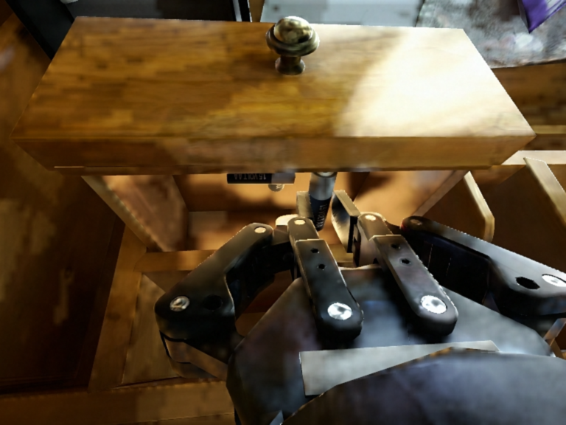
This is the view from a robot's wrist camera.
In this image, the depth of the spot at [306, 85] is roughly 119 millimeters.
Weighing the spot at [13, 137] against the spot at [225, 32] for camera distance, the nearer is the spot at [13, 137].
Along the camera's viewing axis, the spot at [30, 410] is 151 millimeters out.
